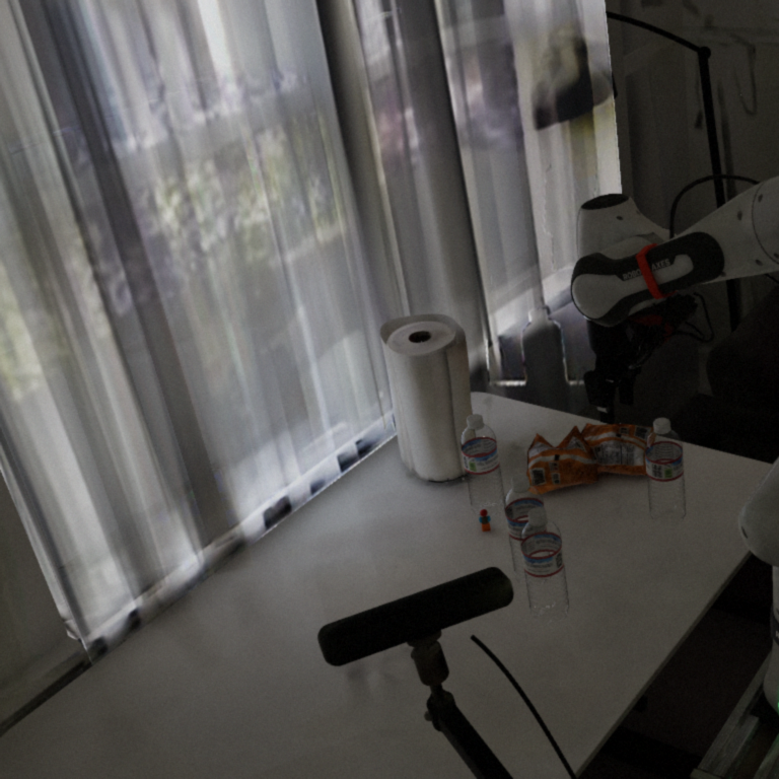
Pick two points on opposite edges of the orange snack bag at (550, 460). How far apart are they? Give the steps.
Actual span ≈ 12.9 cm
Edge pixels: (527, 466), (593, 452)
Apparent span = √((593 - 527)² + (466 - 452)²) = 67 px
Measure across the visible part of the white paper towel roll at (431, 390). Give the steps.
Actual span ≈ 31.6 cm
Edge pixels: (419, 314), (446, 479)
Apparent span = √((446 - 419)² + (479 - 314)²) = 167 px
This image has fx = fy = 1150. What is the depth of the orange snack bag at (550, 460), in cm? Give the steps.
Distance = focal length × actual span / apparent span = 1150 × 12.9 / 67 = 221.4 cm
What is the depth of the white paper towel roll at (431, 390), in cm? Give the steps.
Distance = focal length × actual span / apparent span = 1150 × 31.6 / 167 = 217.6 cm
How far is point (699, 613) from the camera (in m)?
1.78
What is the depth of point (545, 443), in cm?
215.8
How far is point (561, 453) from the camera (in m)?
2.12
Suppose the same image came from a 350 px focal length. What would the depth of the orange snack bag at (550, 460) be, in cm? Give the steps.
Distance = focal length × actual span / apparent span = 350 × 12.9 / 67 = 67.4 cm
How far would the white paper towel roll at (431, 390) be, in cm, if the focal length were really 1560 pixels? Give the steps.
Distance = focal length × actual span / apparent span = 1560 × 31.6 / 167 = 295.2 cm
